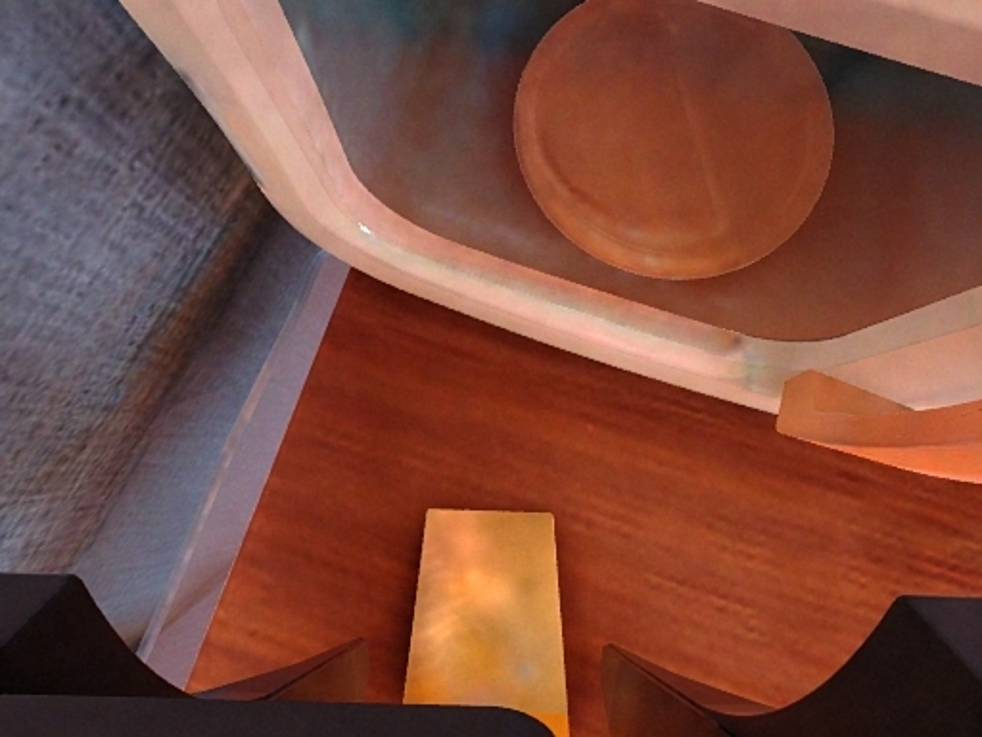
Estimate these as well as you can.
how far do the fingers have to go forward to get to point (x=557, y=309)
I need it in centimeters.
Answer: Approximately 3.7 cm.
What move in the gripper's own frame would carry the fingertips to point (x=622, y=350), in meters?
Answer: It's 0.036 m right, 0.070 m up and 0.038 m forward in the gripper's frame.
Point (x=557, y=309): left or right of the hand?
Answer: Pretty sure it's right.
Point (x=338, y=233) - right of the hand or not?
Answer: no
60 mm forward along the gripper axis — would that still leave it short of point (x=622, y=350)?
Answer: no
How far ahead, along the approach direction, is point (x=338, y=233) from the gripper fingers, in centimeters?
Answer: Something like 4.1 cm.
